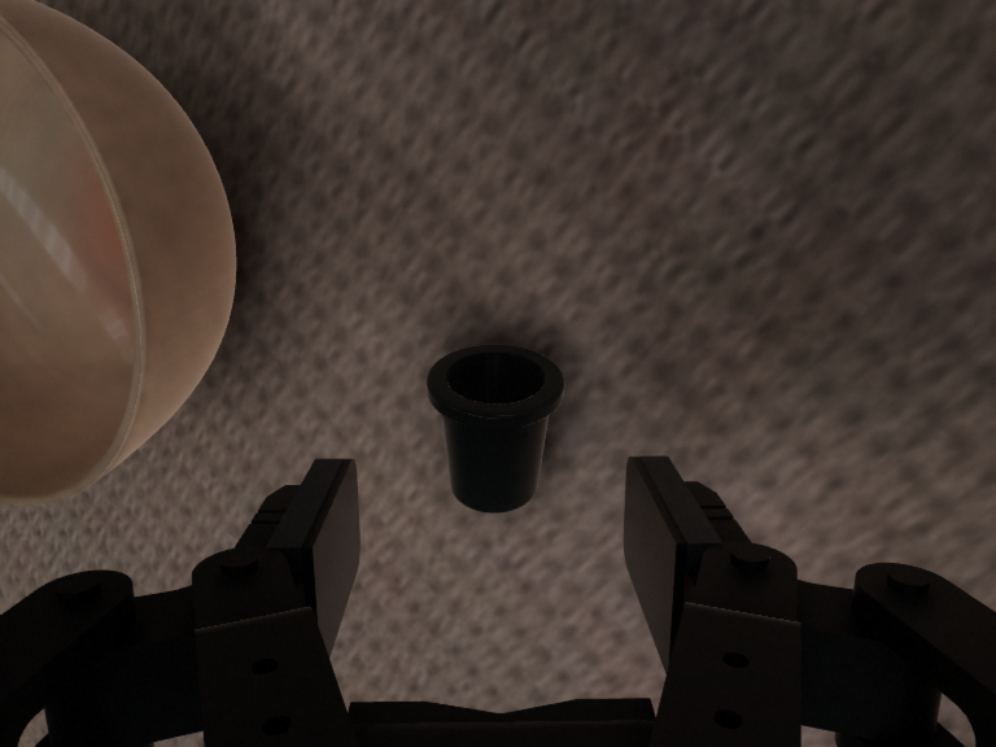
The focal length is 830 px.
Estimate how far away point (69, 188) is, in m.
0.226
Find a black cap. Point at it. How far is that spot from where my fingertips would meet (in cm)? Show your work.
Where the fingertips would meet: pixel (492, 514), depth: about 15.1 cm
Black cap: pixel (479, 414), depth: about 16.5 cm
Ahead = object depth - fingertip depth = 16.5 - 15.1 = 1.4 cm
Right of the fingertips: about -0.3 cm
Down from the fingertips: about -1.7 cm
Total distance = sqrt(ahead^2 + right^2 + down^2) = sqrt(1.4^2 + (-0.3)^2 + (-1.7)^2) = 2.2 cm
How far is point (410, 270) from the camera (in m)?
0.198
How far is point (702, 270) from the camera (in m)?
0.169
